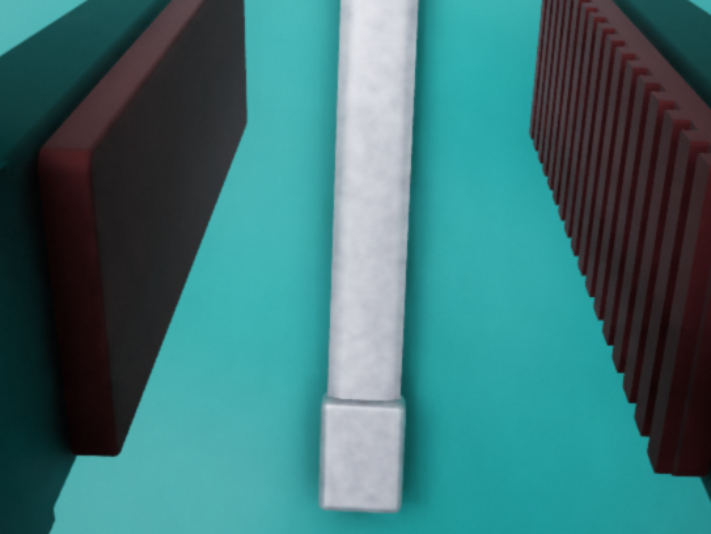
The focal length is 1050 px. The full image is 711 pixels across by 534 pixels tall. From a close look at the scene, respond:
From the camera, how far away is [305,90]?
0.574 feet

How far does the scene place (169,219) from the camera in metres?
0.083

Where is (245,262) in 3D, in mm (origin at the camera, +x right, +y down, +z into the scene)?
(-19, -1, 180)

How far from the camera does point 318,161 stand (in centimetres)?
17.7

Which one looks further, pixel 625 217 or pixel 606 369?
pixel 606 369

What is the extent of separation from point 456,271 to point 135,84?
0.375 feet

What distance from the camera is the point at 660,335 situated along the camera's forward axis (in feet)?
0.225

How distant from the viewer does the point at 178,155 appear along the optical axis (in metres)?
0.086

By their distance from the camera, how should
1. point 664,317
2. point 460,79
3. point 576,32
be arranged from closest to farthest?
point 664,317
point 576,32
point 460,79

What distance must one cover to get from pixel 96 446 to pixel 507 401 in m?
0.125

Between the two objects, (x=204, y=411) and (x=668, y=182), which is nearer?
(x=668, y=182)

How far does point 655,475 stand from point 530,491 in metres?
0.022

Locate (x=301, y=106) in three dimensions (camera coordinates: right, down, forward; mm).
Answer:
(-9, -27, 175)

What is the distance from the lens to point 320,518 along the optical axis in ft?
0.618

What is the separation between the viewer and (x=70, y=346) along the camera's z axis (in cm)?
6.4

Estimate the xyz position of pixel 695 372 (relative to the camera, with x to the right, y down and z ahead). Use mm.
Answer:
(21, 6, 64)

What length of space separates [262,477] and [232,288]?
35 mm

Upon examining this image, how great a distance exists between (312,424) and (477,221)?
0.151ft

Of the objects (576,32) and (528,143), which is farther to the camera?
(528,143)

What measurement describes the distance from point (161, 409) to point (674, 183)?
0.441 feet

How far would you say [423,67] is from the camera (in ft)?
0.571

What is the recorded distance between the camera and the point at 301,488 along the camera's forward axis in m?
0.187

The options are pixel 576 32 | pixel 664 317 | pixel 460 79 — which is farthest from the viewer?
pixel 460 79
